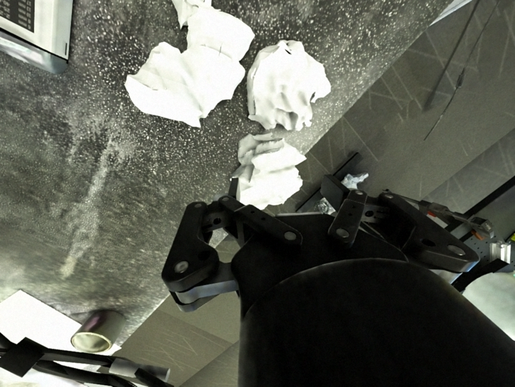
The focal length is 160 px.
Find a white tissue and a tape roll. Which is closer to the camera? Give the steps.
White tissue: at (277, 161), depth: about 21.7 cm
Tape roll: at (110, 326), depth: about 37.5 cm
Depths: 21.7 < 37.5
Answer: white tissue
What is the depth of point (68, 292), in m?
0.370
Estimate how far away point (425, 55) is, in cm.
97.0
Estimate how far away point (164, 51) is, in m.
0.184
